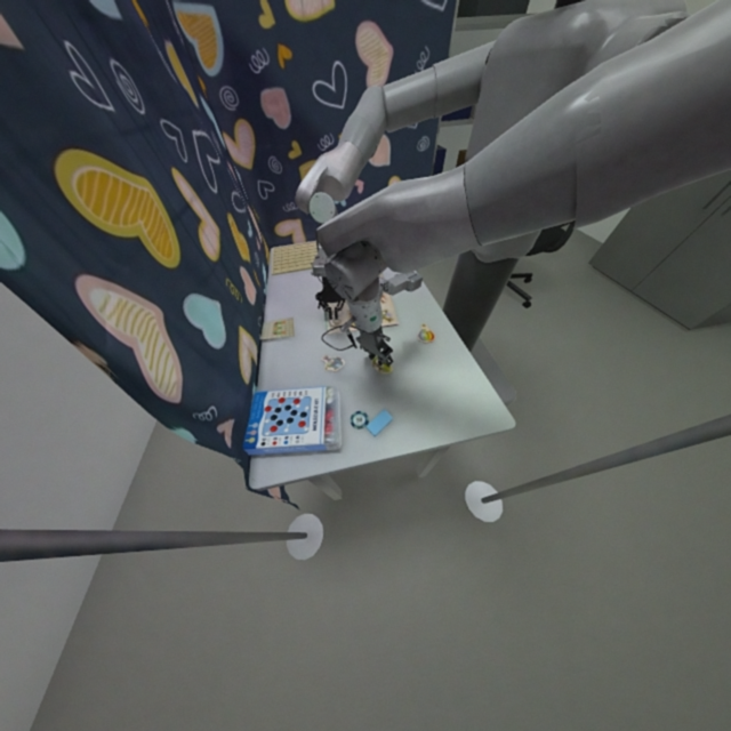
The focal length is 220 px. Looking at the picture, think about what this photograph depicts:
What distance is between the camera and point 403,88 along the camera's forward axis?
0.541 metres

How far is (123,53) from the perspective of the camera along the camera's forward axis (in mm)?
288

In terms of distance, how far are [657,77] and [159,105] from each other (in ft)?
1.880

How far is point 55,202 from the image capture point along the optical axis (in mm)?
188

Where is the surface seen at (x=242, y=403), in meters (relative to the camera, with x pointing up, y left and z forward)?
(-0.075, 0.239, 0.433)

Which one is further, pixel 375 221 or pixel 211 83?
pixel 211 83

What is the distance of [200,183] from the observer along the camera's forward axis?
426 mm

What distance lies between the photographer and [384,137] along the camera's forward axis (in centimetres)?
79.7

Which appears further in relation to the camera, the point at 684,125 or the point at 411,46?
the point at 411,46

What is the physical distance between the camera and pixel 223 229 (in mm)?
481

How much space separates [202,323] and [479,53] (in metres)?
0.843

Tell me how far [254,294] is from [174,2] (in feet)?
2.203

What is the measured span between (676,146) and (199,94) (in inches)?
35.25

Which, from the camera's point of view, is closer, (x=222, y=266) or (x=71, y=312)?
(x=71, y=312)

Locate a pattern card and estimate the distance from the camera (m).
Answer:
(271,330), 0.661 m

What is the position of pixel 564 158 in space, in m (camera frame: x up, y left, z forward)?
(0.141, -0.136, 0.151)

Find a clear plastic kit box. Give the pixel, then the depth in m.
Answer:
(319,447), 0.433 m

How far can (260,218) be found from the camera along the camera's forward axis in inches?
35.78

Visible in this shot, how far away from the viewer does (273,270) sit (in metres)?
0.864
